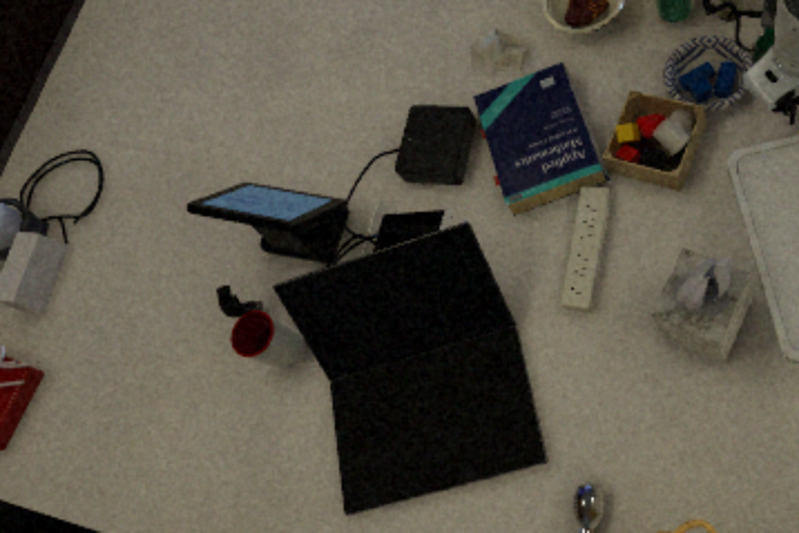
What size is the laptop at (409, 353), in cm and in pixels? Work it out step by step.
Physical size ≈ 38.4 cm
Endpoints: (377, 252), (452, 488)
Size in pixels = √((452 − 377)² + (488 − 252)²) = 248 px
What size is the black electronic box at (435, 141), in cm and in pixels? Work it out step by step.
Physical size ≈ 15.1 cm
Endpoints: (427, 182), (444, 104)
Size in pixels = √((444 − 427)² + (182 − 104)²) = 80 px
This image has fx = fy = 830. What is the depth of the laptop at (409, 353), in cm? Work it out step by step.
Distance = focal length × physical size ÷ size in pixels = 830 × 38.4 ÷ 248 = 128.5 cm
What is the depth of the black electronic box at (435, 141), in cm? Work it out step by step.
Distance = focal length × physical size ÷ size in pixels = 830 × 15.1 ÷ 80 = 156.7 cm
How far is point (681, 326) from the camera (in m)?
1.170
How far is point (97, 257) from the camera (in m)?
1.726
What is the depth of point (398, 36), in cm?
171.9
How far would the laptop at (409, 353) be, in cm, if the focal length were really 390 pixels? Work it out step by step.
Distance = focal length × physical size ÷ size in pixels = 390 × 38.4 ÷ 248 = 60.4 cm
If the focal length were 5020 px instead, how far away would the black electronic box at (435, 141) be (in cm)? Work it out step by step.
Distance = focal length × physical size ÷ size in pixels = 5020 × 15.1 ÷ 80 = 947.5 cm
